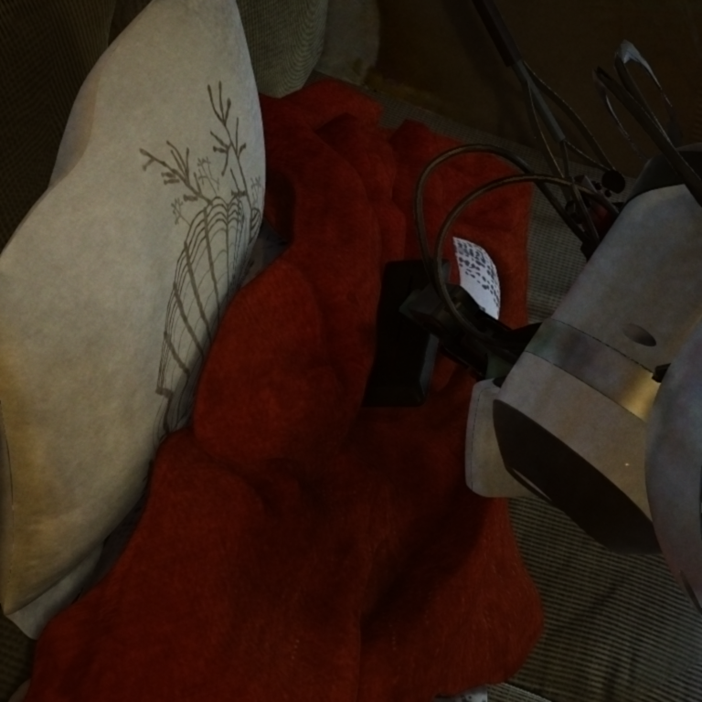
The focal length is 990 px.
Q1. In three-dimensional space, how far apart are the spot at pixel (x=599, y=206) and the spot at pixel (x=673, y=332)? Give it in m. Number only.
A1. 0.161

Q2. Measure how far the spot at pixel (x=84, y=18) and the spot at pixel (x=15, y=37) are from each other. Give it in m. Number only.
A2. 0.098

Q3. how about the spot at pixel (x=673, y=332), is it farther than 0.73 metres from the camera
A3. Nope.

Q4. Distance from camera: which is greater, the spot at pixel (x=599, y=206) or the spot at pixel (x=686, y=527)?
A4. spot at pixel (x=599, y=206)

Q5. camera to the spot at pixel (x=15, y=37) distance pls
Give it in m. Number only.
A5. 0.691

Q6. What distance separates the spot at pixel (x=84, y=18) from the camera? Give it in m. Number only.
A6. 0.775

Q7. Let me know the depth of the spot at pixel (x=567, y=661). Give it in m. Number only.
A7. 0.842

